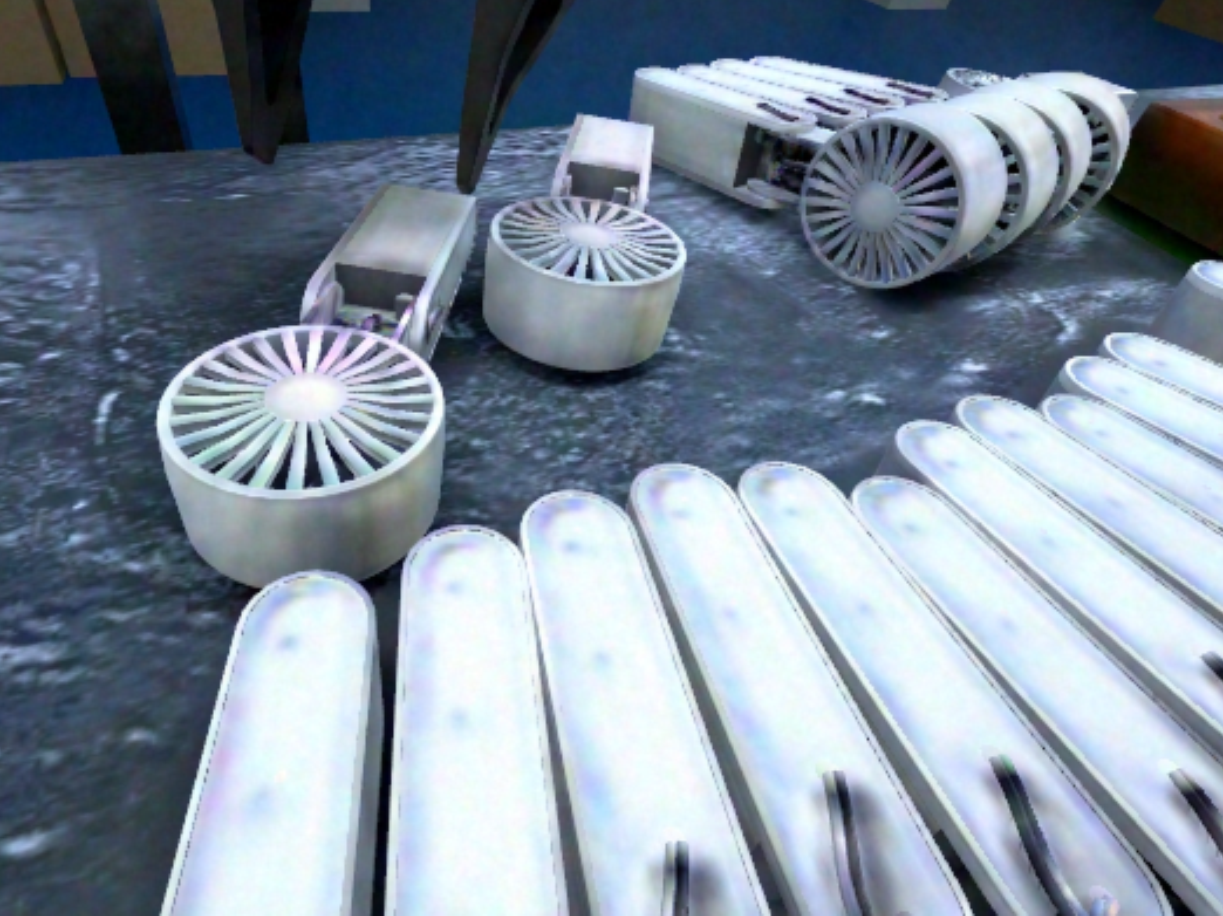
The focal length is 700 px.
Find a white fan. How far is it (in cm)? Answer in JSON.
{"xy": [326, 467], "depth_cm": 15.3}
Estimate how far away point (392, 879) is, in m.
0.095
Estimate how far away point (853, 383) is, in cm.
24.9
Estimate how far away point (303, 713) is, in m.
0.113
